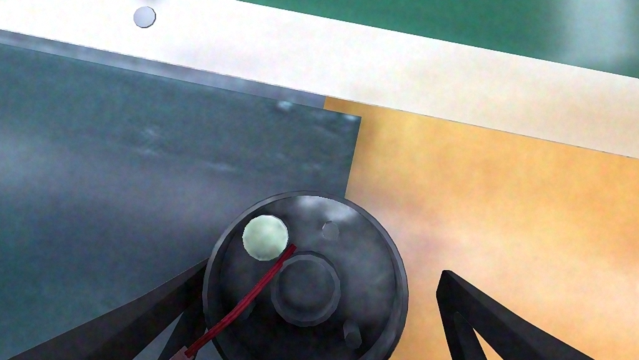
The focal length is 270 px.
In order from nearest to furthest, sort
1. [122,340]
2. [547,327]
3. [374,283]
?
[122,340] → [374,283] → [547,327]

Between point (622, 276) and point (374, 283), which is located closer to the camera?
point (374, 283)

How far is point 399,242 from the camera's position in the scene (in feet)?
0.514

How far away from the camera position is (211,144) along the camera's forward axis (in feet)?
0.528

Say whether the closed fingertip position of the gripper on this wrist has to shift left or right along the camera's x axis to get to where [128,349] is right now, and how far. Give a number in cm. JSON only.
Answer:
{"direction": "left", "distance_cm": 4.8}

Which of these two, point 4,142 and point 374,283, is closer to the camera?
point 374,283

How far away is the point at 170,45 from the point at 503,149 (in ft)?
0.708

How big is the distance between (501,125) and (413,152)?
5.6 cm

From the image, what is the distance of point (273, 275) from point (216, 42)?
155mm

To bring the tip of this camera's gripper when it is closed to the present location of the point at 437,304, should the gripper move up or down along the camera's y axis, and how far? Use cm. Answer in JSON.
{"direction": "down", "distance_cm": 3.3}

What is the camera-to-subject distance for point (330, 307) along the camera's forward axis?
7.8cm

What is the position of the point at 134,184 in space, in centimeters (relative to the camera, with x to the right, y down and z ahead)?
(-11.2, 0.2, 16.0)

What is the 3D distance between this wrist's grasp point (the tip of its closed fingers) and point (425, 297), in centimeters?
8.1

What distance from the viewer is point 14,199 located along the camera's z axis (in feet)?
0.528

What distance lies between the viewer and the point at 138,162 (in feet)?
0.528

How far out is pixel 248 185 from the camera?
159mm

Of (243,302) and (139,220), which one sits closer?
(243,302)

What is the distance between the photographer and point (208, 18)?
0.169 m

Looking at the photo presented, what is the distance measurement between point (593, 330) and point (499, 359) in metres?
0.056

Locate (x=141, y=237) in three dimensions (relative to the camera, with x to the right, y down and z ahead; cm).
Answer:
(-10.6, 3.4, 15.8)

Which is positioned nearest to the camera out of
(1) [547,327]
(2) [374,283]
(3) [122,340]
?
(3) [122,340]

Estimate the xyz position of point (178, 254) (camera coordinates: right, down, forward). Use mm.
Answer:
(-83, 44, 157)

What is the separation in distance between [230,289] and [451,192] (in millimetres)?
133

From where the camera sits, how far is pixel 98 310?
0.511 feet

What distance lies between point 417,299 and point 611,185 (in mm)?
132

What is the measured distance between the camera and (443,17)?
0.554 feet

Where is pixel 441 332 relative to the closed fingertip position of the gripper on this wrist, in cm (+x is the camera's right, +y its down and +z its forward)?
(6.7, 4.9, 4.5)
